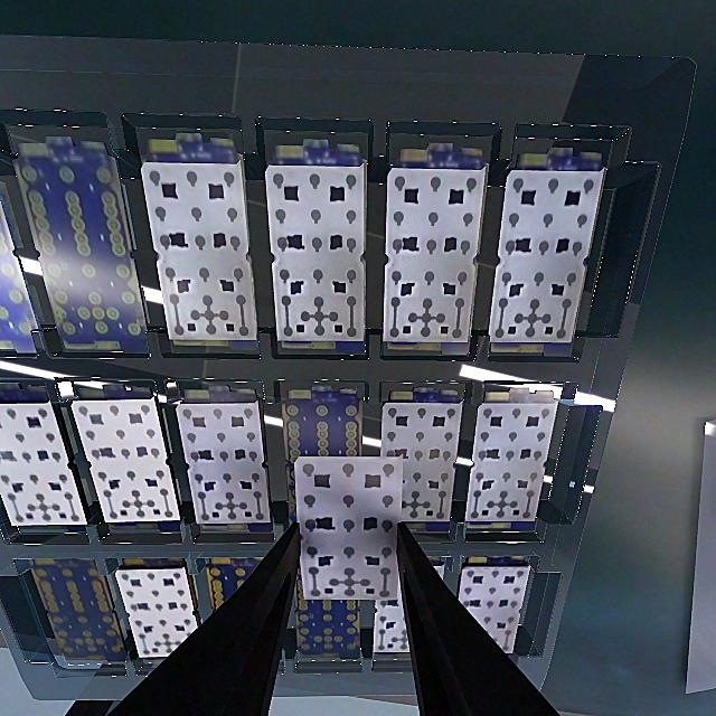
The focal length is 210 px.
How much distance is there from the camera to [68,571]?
133 mm

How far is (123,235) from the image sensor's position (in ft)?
0.319

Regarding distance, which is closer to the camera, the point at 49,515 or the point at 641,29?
the point at 641,29

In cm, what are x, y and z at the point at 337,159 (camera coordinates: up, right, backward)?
(8.8, -0.9, -9.3)

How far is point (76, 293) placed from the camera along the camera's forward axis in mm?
102

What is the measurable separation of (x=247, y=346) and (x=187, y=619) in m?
0.192

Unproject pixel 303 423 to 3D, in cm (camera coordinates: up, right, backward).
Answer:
(-3.6, -3.0, -11.6)

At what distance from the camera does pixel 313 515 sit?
3.46 inches

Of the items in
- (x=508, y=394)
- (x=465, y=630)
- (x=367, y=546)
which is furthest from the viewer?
(x=508, y=394)

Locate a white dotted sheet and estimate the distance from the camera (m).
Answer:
[360, 547], 0.090 m

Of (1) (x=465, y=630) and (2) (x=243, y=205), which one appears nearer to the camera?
(1) (x=465, y=630)

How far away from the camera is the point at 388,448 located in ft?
0.391

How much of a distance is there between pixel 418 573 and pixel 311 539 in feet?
0.161

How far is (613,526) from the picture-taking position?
14.7 cm

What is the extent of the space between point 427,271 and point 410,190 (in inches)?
1.42

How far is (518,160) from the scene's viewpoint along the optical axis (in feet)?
0.307

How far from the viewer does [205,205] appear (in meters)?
0.095

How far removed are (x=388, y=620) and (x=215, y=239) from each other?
0.841 ft
